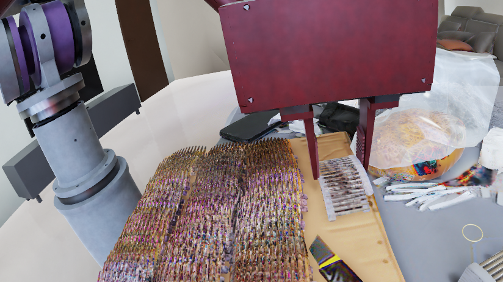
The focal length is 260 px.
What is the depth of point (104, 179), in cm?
33.5
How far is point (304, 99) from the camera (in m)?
0.20
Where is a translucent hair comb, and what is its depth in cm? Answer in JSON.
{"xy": [349, 165], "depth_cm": 25.5}
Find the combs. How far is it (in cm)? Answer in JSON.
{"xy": [260, 212], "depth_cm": 24.4}
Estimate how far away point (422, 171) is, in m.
0.26
